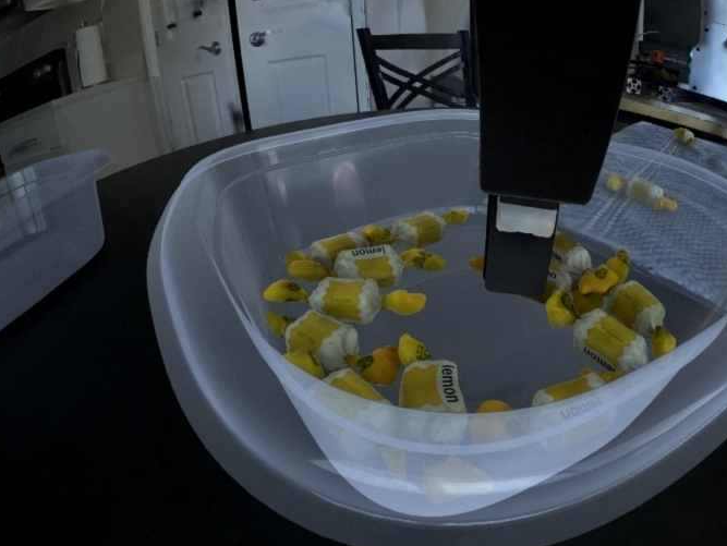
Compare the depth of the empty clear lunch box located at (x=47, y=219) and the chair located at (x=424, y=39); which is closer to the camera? empty clear lunch box
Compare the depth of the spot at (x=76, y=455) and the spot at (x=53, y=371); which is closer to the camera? spot at (x=76, y=455)
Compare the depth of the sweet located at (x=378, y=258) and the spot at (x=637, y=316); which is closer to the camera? spot at (x=637, y=316)
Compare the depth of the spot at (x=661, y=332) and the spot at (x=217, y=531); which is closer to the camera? spot at (x=217, y=531)
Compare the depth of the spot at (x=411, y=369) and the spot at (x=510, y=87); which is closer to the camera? spot at (x=510, y=87)
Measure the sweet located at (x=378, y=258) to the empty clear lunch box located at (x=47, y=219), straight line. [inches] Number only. 6.7
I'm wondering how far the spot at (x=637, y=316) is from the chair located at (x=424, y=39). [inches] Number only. 48.7
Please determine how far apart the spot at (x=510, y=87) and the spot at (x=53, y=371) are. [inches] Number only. 7.1
